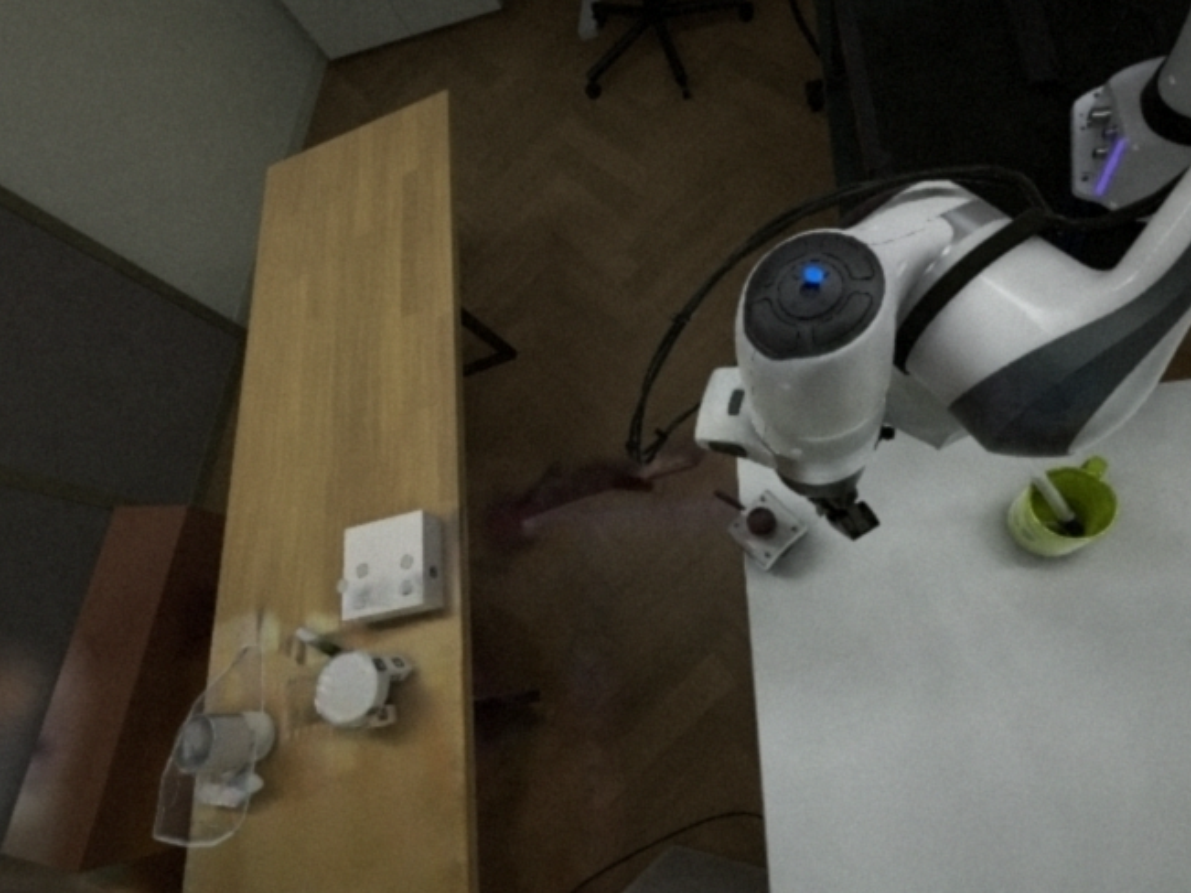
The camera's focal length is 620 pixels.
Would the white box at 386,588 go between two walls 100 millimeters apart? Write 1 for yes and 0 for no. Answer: 0
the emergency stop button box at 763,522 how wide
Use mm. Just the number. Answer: 82
